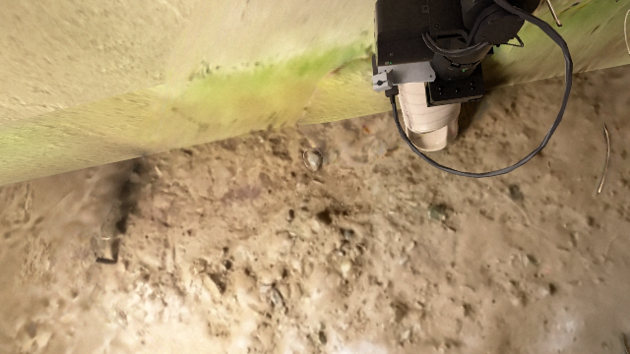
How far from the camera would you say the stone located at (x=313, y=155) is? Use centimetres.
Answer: 86.6 cm.
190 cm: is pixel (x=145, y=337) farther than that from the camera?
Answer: No.
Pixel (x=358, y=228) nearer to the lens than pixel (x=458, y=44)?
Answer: No.
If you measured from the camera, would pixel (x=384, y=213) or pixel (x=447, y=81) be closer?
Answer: That's pixel (x=447, y=81).
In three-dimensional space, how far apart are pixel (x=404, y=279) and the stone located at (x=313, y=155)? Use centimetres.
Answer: Around 34.7 cm, point to point.
